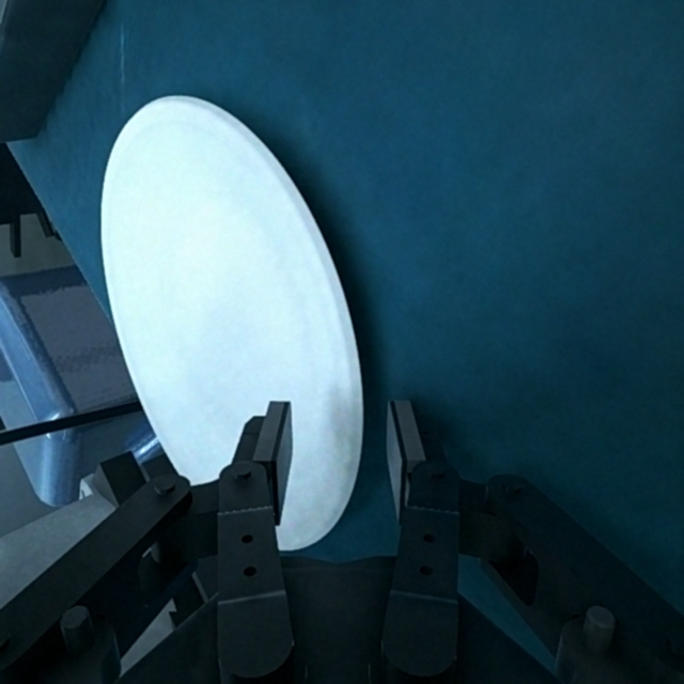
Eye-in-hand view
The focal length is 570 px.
Query: What's the range from the camera to the spot at (530, 291)?
Result: approximately 0.153 metres
Query: From the camera, how far is the spot at (161, 79)?
Result: approximately 0.262 metres
Query: What's the depth to the spot at (560, 651)?
Result: approximately 0.110 metres
Query: Estimate depth: the spot at (631, 631).
Result: approximately 0.102 metres
Query: Estimate how far the spot at (63, 50) lies from the spot at (560, 651) in the physical scene.
Result: approximately 0.354 metres
